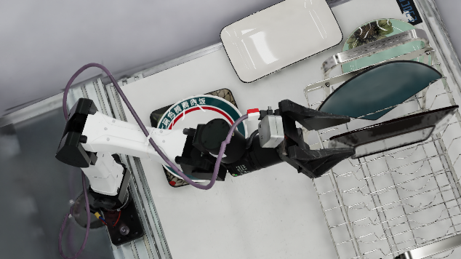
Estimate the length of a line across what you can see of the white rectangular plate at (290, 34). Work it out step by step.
Real span ≈ 25.8 cm
Edges: (228, 58), (332, 13)
Apparent span = √((332 - 228)² + (58 - 13)²) = 113 px
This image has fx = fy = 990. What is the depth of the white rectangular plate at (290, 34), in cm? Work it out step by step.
Depth = focal length × real span / apparent span = 990 × 25.8 / 113 = 226.0 cm
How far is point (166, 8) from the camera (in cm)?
213.0
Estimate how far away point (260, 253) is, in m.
2.099
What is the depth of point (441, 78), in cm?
176.1
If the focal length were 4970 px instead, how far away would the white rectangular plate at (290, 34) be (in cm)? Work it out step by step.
Depth = focal length × real span / apparent span = 4970 × 25.8 / 113 = 1134.7 cm
